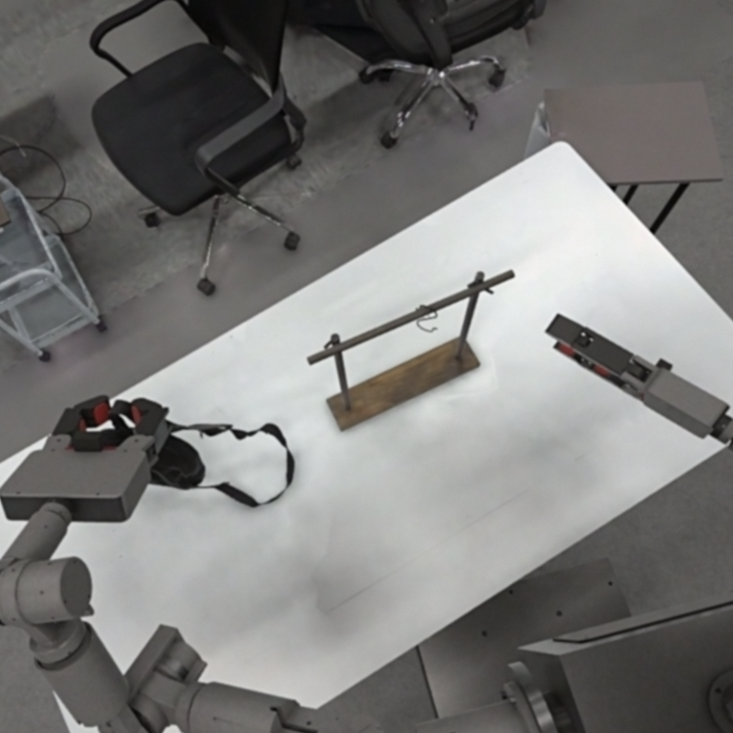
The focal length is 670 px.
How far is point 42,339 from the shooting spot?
2.321 m

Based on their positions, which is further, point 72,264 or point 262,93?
point 72,264

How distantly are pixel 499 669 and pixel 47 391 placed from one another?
5.730 feet

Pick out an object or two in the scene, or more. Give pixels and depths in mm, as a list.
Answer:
- wooden stand (428, 376): 1492 mm

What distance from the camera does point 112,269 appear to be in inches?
98.22

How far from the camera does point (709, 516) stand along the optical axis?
2.132 metres

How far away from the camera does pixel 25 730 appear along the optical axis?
1918 millimetres

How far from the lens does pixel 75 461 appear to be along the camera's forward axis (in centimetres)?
91.7

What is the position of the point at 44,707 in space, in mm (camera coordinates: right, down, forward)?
(-989, 1048, 1942)

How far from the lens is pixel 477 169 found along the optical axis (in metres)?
2.615

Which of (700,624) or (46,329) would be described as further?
(46,329)

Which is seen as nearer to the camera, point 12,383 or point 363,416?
point 363,416

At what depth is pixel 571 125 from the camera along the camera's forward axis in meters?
1.819

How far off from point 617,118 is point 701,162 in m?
0.234

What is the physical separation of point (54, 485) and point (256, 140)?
4.666 ft

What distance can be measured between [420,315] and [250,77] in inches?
52.39

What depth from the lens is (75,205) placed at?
8.543ft

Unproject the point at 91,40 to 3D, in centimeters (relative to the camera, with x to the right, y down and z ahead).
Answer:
(-81.5, -95.8, 197.5)
